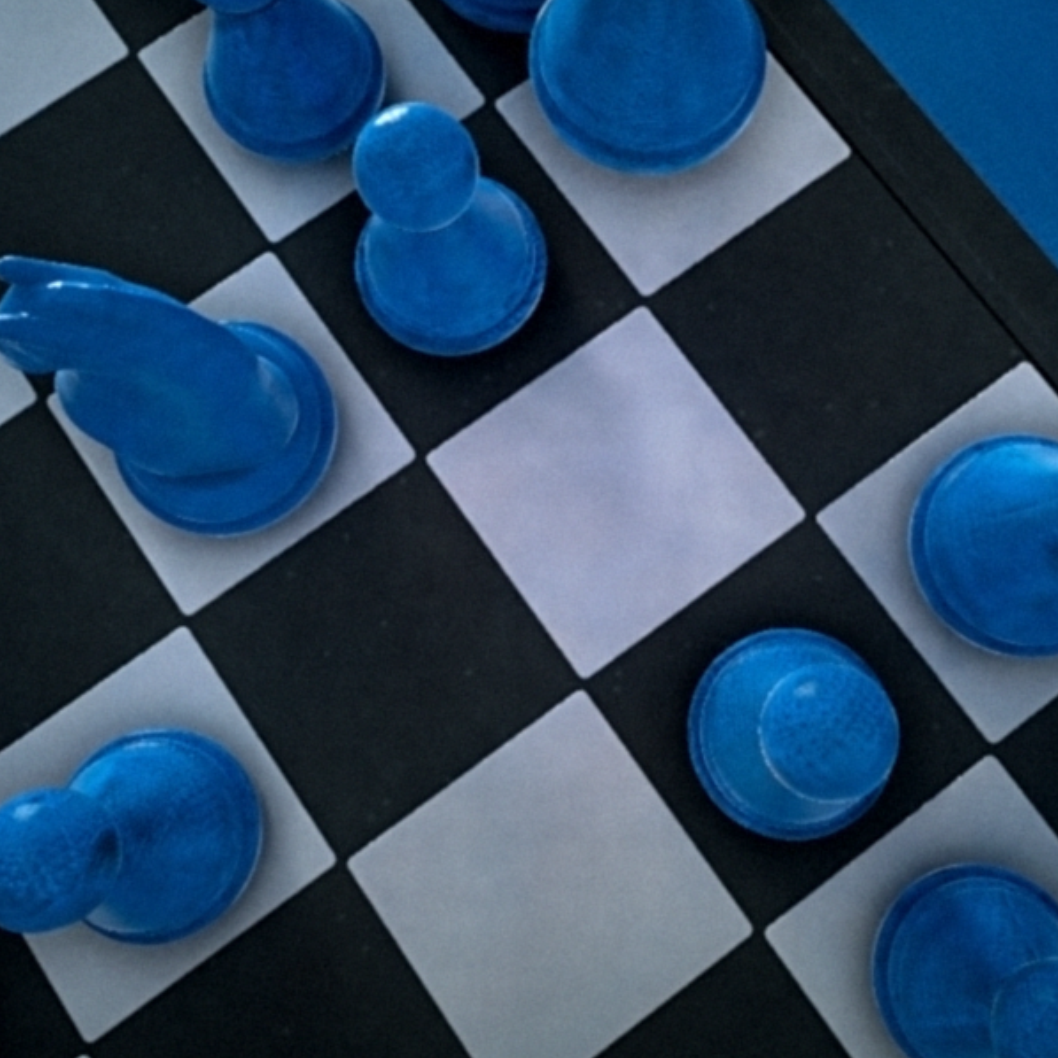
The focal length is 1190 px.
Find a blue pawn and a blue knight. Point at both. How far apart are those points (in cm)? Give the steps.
Blue pawn: at (147, 878), depth ≈ 7.7 cm
Blue knight: at (252, 397), depth ≈ 7.9 cm
Gap across the image ≈ 3.2 cm
Depth gap = 7.9 − 7.7 = 0.2 cm
Total distance = √(gap across the image² + depth gap²) = √(3.2² + 0.2²) = 3.2 cm
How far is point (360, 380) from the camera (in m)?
0.10
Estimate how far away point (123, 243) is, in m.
0.10
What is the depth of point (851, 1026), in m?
0.08
